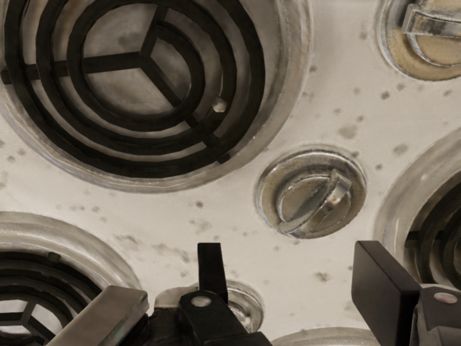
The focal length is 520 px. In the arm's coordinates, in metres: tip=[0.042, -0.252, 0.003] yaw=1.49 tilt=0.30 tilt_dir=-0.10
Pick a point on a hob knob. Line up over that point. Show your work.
Hob knob: at (320, 187)
Spot straight below the gripper: (260, 150)
Gap right in the image: about 0.029 m
Gap up in the image: about -0.020 m
Image right, in the arm's axes = (cos(yaw), sin(yaw)) = (cos(1.49), sin(1.49)) = (0.081, 0.997)
Image up, in the arm's axes = (-sin(yaw), cos(yaw)) = (-0.997, 0.081)
Move = gap right * image right + gap up * image up = 0.029 * (0.081, 0.997) + (-0.020) * (-0.997, 0.081) = (0.022, 0.027) m
Target = tip + move = (0.042, -0.252) + (0.022, 0.027) = (0.064, -0.225) m
Length of the move = sqrt(0.022^2 + 0.027^2) = 0.035 m
Lined up before the move (within 0.02 m)? 0.035 >= 0.02, so no
